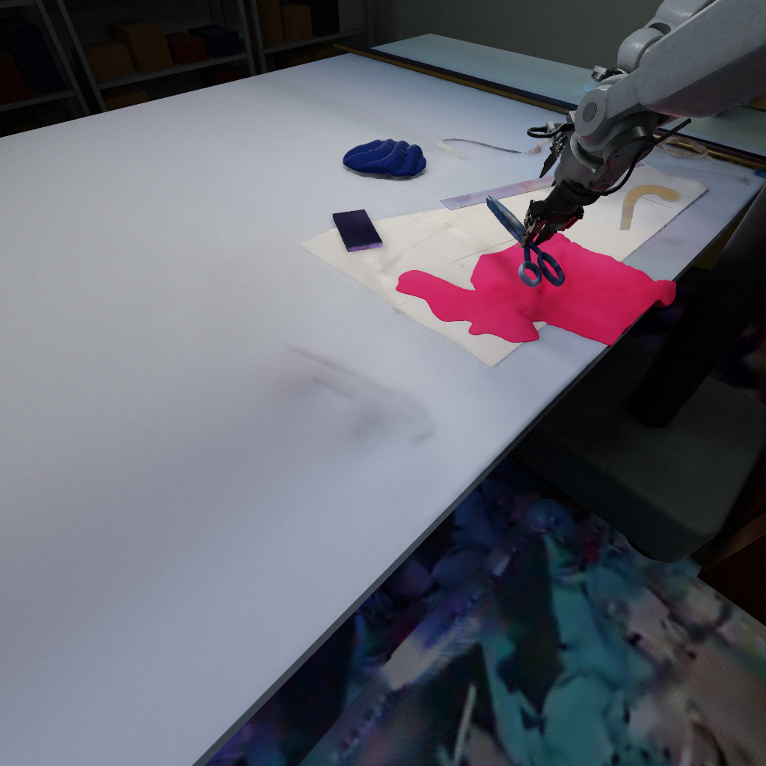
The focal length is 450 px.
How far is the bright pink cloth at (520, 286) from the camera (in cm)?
90.0
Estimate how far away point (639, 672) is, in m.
1.136
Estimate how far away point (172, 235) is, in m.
1.045
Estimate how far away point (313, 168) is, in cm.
128.4
